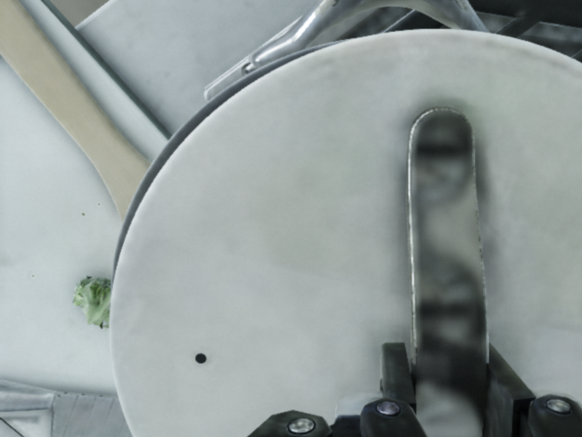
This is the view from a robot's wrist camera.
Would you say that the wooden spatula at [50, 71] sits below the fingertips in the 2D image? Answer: no
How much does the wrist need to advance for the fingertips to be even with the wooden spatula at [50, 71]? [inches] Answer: 6.5 inches
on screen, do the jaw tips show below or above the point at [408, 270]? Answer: below
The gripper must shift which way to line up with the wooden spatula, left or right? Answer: left
